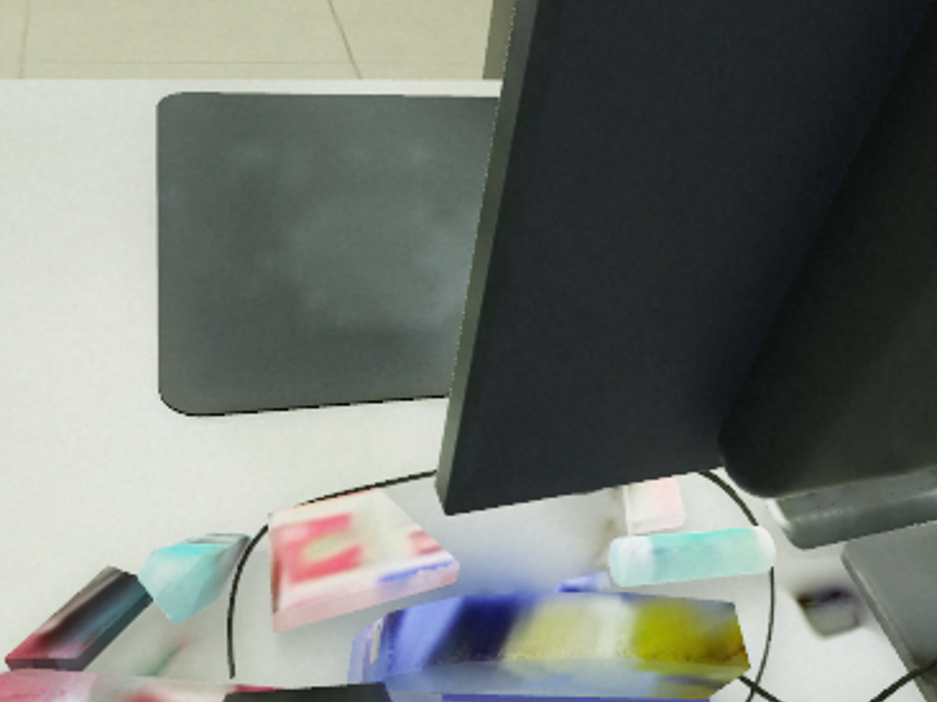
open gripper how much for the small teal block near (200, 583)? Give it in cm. ~2.6 centimetres.
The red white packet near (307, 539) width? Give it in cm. ~6.4 centimetres.
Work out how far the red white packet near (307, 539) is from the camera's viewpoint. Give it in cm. ~33.7 centimetres.
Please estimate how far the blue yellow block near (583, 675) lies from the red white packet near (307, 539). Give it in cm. ~12.2 centimetres.
